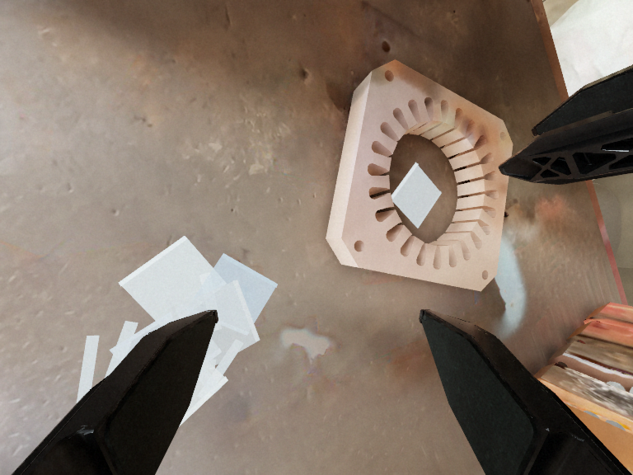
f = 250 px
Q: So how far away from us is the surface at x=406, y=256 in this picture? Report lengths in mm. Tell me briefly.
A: 154 mm, roughly.
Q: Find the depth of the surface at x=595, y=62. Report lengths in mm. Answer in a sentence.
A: Its depth is about 693 mm.
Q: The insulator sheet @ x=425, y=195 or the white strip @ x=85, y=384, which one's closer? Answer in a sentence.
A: The white strip is closer to the camera.
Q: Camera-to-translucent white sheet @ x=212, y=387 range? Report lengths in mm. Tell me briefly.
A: Roughly 122 mm from the viewpoint.
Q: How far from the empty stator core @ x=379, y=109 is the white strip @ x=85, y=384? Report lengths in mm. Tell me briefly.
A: Approximately 203 mm.
